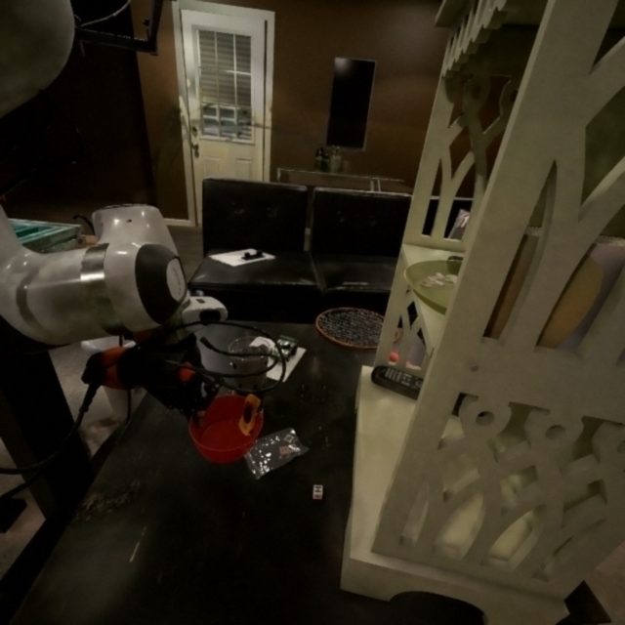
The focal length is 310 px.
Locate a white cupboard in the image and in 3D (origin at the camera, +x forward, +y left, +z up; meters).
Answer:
[542, 511], at (0.325, -0.242, -0.210)

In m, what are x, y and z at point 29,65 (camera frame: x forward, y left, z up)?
(0.197, 0.181, 0.158)

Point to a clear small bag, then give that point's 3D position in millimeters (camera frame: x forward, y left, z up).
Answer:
(273, 449), at (605, 76, -269)

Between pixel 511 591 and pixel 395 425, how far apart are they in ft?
0.870

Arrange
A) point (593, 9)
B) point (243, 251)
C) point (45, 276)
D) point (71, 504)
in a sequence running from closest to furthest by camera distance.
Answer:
point (593, 9) < point (45, 276) < point (71, 504) < point (243, 251)

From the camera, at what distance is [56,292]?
11.05 inches

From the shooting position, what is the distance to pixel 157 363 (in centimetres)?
36.2

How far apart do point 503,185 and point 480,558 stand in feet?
1.370

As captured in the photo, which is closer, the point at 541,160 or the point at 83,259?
the point at 541,160

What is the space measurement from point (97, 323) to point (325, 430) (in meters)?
0.514

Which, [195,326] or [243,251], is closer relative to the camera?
[195,326]

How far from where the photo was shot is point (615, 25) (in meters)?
0.410

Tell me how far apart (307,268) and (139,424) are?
1135 mm

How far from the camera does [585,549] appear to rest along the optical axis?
12.88 inches

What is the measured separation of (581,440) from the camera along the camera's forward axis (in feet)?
1.246

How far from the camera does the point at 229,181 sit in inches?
67.79

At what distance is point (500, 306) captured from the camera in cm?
25.0

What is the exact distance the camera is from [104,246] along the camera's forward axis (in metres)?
0.309

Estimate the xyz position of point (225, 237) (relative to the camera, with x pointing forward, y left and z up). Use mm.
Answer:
(1786, 506, 433)
